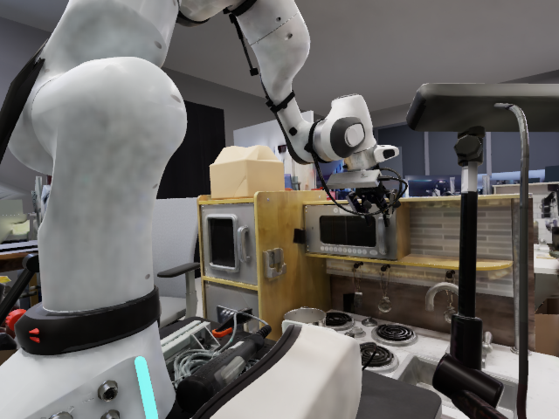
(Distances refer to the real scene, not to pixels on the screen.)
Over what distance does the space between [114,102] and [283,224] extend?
2.456 feet

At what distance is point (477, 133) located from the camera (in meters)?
0.294

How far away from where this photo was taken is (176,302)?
1.650 meters

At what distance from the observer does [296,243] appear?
103.7 cm

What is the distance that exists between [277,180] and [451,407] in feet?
2.408

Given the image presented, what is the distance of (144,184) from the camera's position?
12.85 inches

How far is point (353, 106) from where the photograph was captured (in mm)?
709

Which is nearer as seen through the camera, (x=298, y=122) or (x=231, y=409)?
(x=231, y=409)

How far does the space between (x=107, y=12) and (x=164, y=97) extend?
0.142m

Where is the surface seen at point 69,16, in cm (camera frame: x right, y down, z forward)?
(-22.6, -20.8, 34.3)

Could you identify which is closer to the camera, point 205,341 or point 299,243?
point 205,341

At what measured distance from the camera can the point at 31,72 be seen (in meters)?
0.335

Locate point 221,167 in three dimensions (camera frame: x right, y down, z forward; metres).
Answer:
(-0.183, -0.134, 1.001)

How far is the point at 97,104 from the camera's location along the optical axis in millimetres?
263

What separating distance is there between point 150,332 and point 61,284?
10.6 cm

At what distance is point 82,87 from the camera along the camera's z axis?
0.269m

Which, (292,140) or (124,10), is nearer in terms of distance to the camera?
(124,10)
